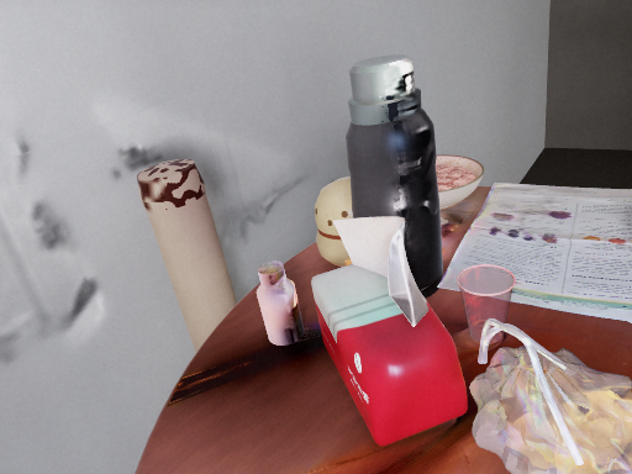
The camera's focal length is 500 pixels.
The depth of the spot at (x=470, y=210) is 34.3 inches.
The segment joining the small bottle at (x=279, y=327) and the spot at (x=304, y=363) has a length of 2.1 inches.
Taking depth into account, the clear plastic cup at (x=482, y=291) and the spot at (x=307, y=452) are 10.6 inches apart.
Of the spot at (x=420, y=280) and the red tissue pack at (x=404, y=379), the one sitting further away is the spot at (x=420, y=280).
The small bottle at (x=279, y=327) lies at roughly 24.2 inches from the camera.
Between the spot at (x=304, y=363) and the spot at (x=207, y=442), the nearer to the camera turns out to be the spot at (x=207, y=442).
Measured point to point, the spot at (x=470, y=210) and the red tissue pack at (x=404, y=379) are 19.8 inches apart.
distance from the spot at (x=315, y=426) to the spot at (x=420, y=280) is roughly 9.3 inches
